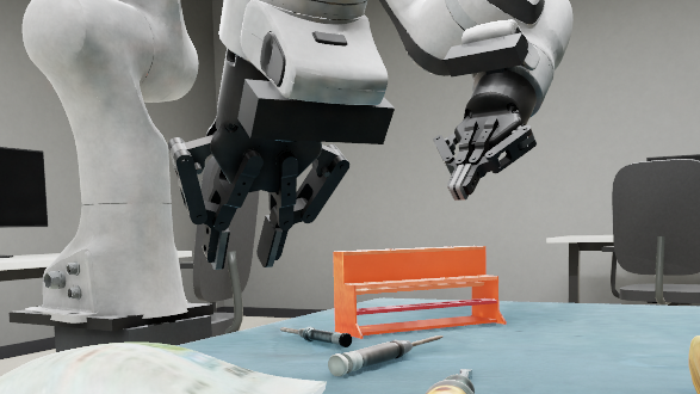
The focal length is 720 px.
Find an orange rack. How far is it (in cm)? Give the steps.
Pixel: (375, 278)
Edge pixels: (417, 248), (420, 329)
Span in the image = sqrt((420 - 417)^2 + (329 - 248)^2) = 81 px
True span ≈ 8.7 cm
Depth = focal length * true span / span in the image = 720 * 8.7 / 81 = 77.3 cm
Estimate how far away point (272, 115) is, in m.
0.413
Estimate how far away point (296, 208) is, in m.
0.558
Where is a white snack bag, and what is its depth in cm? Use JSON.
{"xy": [118, 385], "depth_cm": 37.2}
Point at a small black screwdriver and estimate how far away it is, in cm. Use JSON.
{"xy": [310, 337], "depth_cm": 69.4}
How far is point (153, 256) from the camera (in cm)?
88.5
